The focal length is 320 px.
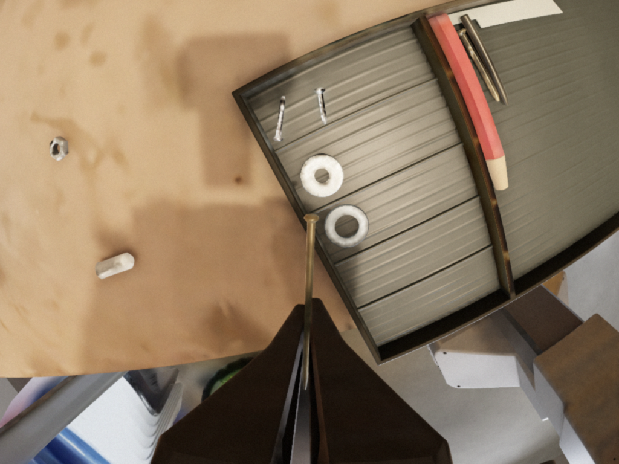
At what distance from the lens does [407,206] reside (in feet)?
0.460

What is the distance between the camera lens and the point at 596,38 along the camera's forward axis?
0.104 meters

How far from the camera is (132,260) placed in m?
0.148

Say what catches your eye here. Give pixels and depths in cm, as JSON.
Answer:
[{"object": "washer", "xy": [334, 180], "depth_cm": 13.4}, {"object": "small silver cylinder", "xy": [128, 259], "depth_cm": 14.6}]

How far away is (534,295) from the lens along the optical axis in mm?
561

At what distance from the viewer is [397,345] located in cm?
16.1

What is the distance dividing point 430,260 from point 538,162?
0.080m

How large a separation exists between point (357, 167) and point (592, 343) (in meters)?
0.562

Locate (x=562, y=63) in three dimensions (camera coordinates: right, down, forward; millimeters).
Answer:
(134, -90, 112)

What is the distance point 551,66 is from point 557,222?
0.286 ft

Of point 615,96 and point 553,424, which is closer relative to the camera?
point 615,96

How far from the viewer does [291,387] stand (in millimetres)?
65

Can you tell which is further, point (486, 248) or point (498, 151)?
point (486, 248)

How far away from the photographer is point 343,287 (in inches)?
5.68

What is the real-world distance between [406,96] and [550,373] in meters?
0.533

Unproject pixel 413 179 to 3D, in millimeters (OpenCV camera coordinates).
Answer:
(47, -24, 136)

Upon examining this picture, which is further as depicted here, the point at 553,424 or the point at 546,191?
the point at 553,424

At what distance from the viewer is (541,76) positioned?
0.116 meters
